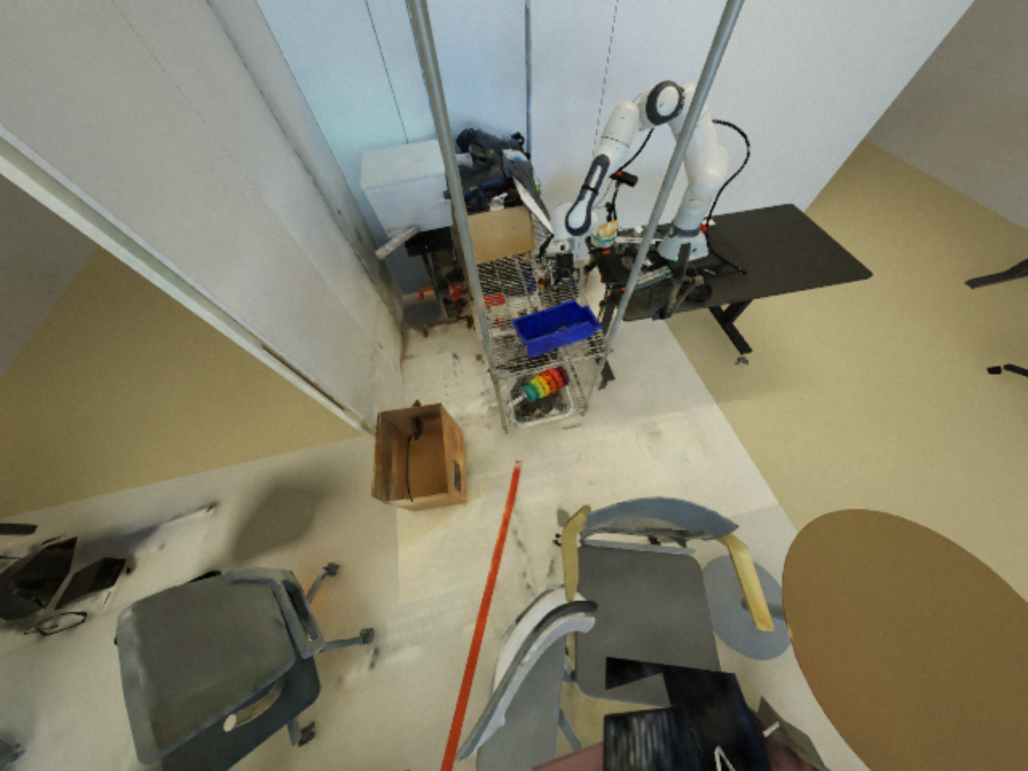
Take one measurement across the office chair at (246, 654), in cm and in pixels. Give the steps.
Physical size ≈ 57.1 cm
Opposite edges: (228, 570), (265, 740)
Size in pixels = sqrt((265 - 228)^2 + (740 - 570)^2) = 174 px
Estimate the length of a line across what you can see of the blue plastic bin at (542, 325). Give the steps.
Physical size ≈ 16.9 cm
Opposite edges: (551, 307), (564, 345)
Size in pixels = sqrt((564 - 551)^2 + (345 - 307)^2) = 40 px
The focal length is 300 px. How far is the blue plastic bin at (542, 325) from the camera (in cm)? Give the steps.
Distance = focal length * physical size / size in pixels = 300 * 16.9 / 40 = 126.8 cm
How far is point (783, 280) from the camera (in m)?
1.380
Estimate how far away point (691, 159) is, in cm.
107.5
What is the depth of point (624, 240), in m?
1.494
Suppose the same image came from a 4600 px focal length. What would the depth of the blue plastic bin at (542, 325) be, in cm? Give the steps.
Distance = focal length * physical size / size in pixels = 4600 * 16.9 / 40 = 1943.5 cm
